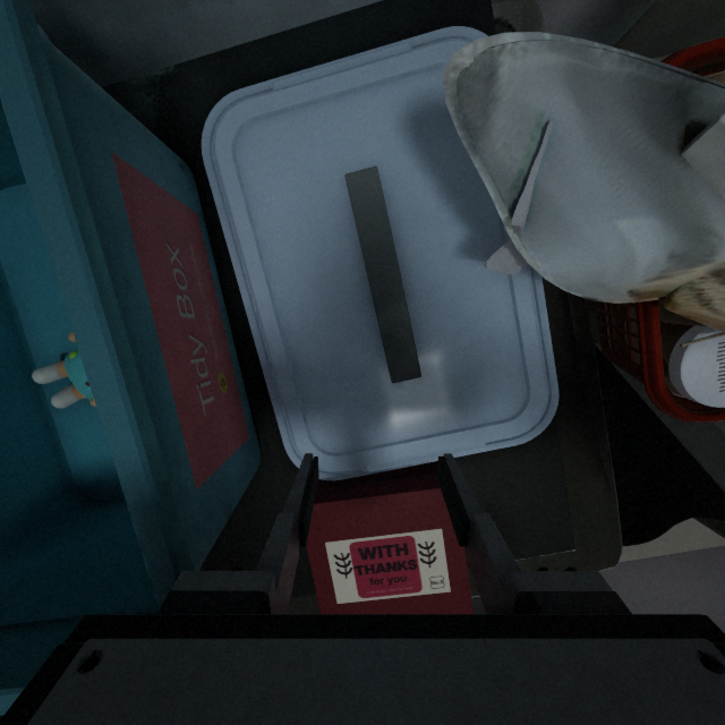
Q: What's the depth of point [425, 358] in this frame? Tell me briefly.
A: Point [425, 358] lies at roughly 22.9 cm from the camera.
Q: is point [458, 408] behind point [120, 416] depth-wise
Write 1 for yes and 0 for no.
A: 1
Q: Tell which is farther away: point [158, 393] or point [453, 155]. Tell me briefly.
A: Of point [158, 393] and point [453, 155], the one farther from the camera is point [453, 155].
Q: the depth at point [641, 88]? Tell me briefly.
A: In camera coordinates, point [641, 88] has a depth of 11.9 cm.
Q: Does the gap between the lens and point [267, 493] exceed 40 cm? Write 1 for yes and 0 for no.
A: 0
